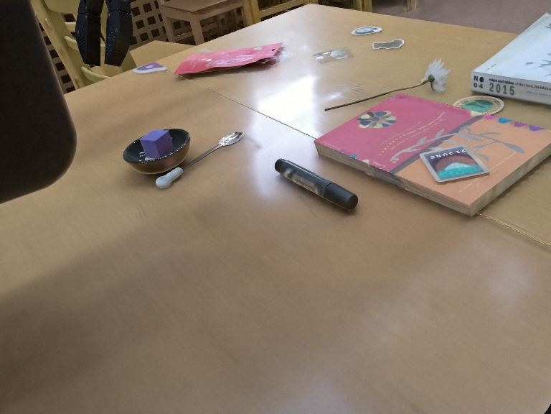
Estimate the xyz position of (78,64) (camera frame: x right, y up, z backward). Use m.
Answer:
(-0.652, 0.471, -1.686)

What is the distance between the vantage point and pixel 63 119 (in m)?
0.354

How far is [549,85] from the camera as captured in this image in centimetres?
61.9

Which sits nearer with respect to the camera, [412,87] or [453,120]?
[453,120]

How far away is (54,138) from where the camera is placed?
1.135 feet

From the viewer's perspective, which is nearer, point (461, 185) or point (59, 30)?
point (461, 185)

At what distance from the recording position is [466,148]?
21.88 inches

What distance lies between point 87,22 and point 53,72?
0.476 metres

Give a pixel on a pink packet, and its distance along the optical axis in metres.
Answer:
(248,54), 1.002 metres

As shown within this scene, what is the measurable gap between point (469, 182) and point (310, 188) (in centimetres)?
16.6

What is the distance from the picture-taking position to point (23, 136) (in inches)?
13.00

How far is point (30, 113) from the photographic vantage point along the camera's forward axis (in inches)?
12.96

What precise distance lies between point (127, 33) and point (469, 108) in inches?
19.39

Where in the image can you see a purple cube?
(153, 145)

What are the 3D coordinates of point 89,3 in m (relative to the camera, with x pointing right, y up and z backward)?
(-0.278, 0.304, -0.762)

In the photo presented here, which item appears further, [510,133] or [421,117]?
[421,117]

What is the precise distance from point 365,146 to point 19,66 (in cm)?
39.2

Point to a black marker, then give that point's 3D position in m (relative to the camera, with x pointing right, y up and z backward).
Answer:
(313, 182), at (0.042, 0.027, -0.562)

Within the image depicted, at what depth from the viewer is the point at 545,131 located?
0.557m

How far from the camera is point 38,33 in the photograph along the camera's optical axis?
333mm
